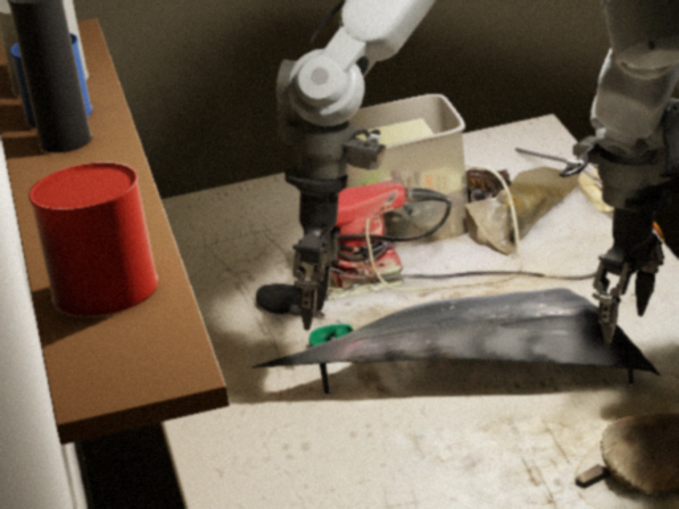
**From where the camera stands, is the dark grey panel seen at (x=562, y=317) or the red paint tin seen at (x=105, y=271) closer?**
the red paint tin

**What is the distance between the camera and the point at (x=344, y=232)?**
297 cm

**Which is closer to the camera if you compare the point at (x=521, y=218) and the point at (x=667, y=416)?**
the point at (x=667, y=416)

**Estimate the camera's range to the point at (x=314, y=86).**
257 cm

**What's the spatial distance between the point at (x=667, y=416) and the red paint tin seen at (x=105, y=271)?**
78 cm

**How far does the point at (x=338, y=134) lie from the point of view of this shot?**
261 cm

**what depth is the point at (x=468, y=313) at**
272 cm

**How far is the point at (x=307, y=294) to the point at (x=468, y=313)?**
22 cm

